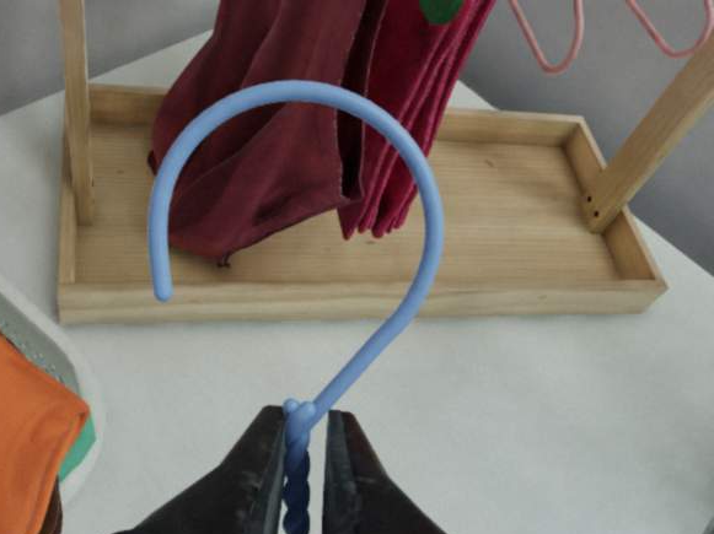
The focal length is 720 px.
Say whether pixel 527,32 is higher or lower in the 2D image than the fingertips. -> higher
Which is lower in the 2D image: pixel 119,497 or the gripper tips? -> pixel 119,497
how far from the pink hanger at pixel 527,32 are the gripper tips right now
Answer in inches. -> 10.2 inches
